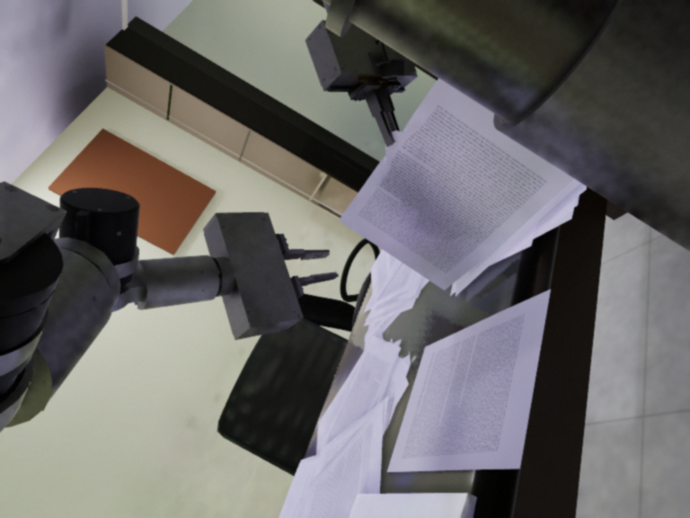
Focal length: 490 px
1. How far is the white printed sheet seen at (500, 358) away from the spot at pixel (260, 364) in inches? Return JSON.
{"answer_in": 47.9}
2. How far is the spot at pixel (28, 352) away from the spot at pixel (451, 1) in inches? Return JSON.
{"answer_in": 12.9}
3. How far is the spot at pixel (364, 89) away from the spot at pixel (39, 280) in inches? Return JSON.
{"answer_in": 20.3}
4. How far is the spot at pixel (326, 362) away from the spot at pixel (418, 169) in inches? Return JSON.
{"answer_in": 43.6}
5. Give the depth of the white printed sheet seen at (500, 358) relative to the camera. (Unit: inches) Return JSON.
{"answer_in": 23.5}
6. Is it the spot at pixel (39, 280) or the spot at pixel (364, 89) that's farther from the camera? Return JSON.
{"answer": "spot at pixel (364, 89)"}
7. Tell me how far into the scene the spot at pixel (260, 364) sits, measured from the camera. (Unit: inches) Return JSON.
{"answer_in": 66.4}
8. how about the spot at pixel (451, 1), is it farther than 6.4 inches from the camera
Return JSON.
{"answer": true}
